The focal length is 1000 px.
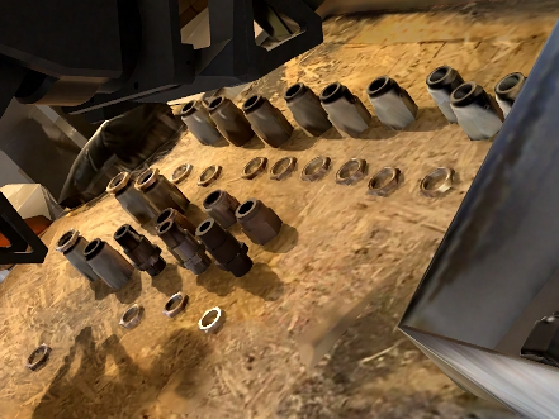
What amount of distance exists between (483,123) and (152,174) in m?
0.33

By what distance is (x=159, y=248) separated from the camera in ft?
2.85

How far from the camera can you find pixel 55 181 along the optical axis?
4.173 ft

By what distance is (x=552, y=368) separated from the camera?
16.59 inches

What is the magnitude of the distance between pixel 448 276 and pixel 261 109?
39.0cm

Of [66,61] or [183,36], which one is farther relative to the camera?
[183,36]

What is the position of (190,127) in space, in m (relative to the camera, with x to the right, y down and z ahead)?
(-0.088, -0.082, 0.993)

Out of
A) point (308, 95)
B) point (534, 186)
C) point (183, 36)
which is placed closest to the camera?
point (534, 186)

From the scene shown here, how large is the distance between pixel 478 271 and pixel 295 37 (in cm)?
15.8

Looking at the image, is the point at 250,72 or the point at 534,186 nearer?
the point at 250,72

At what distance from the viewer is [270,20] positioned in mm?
1031

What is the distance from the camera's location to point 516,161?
21.60 inches

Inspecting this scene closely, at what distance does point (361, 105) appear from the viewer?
83.1cm

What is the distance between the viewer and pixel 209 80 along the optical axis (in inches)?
18.86

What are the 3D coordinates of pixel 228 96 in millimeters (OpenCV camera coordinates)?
(-53, -118, 1045)

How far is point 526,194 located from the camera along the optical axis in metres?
0.55

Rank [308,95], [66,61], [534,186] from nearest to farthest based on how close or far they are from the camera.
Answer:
[66,61] → [534,186] → [308,95]

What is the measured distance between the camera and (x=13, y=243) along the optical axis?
0.90 m

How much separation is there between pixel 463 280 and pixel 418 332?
5.0 cm

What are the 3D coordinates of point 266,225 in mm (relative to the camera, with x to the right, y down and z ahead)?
(-10, 13, 789)

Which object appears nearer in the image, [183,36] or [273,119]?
[273,119]

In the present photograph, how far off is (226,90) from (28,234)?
0.941 ft

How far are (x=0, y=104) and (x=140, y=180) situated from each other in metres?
0.49
